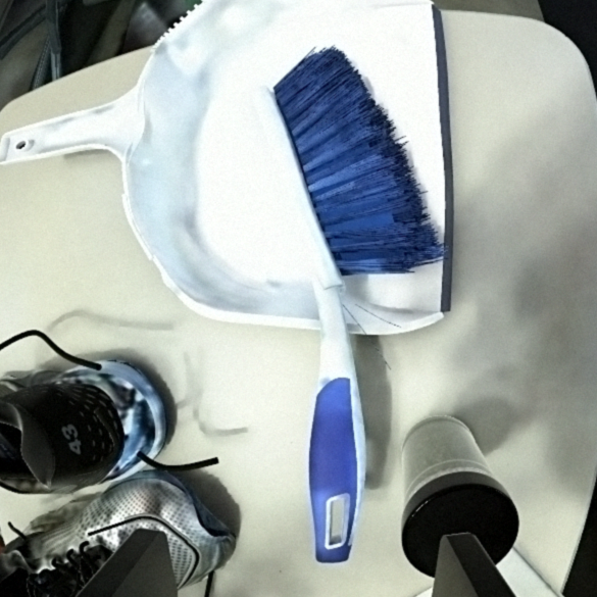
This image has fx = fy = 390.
1. How far is the shoe at x=52, y=437 located from the spot at pixel x=11, y=465 in centimeters? Answer in a sentence.
They're about 12.0 cm apart.
2. Estimate how far from the lens the spot at pixel x=11, y=465 is. Give it in centimeters. Tell me briefly.
Roughly 23.5 cm from the viewpoint.
3. Please tell me the depth of the spot at pixel x=84, y=497 as seen from the camera. Give it in centimeters. Answer in a sentence.
The camera is 29.7 cm from the spot at pixel x=84, y=497.
